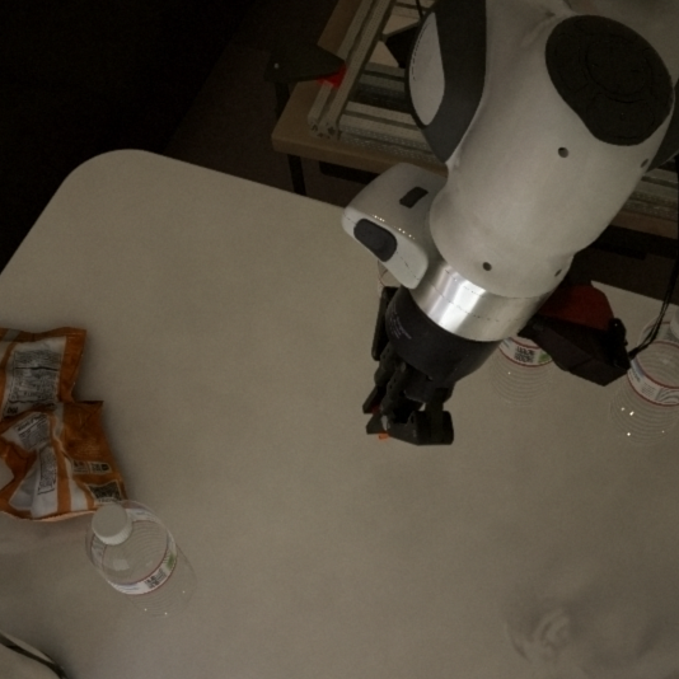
distance camera pixel (258,668) -> Approximately 80.5 centimeters
depth of the water bottle seen at (141,562) -> Approximately 69.5 centimeters
Tell me the distance between the water bottle seen at (141,562) and the orange snack bag seen at (61,488). -> Approximately 18.0 centimeters
